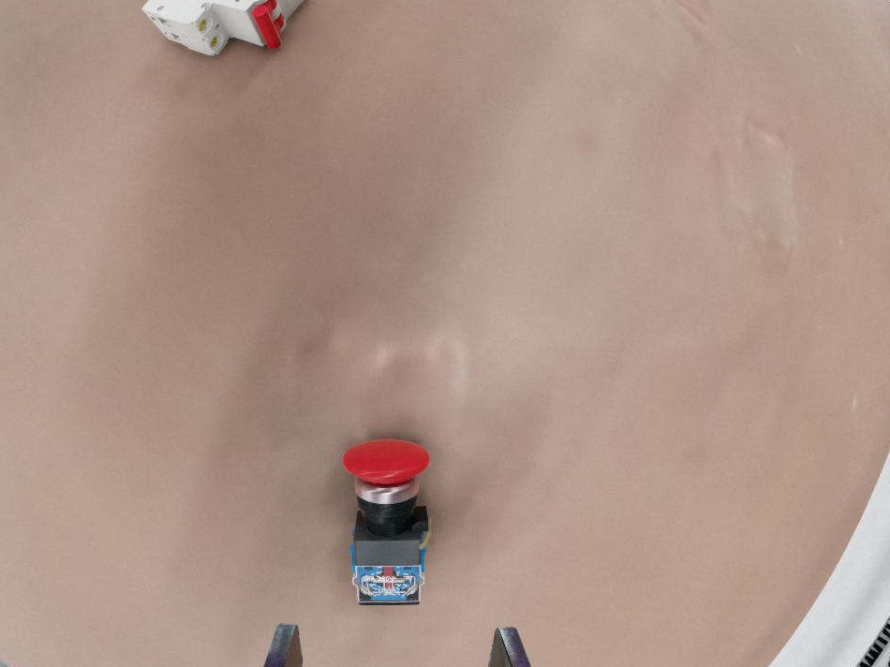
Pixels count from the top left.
Pixel (x=564, y=273) on the left side of the tool? Return a boolean. -> false
Is pixel (x=350, y=115) on the gripper's right or left side? Answer in a sentence. -> Compared with the jaws, pixel (x=350, y=115) is off to the left.
what's the forward distance to the red push button at (x=374, y=466) from the fingertips along the gripper's pointing direction
Use cm. Answer in a sentence. -> In the pointing direction, the distance still to close between the jaws and the red push button at (x=374, y=466) is 5.0 cm.
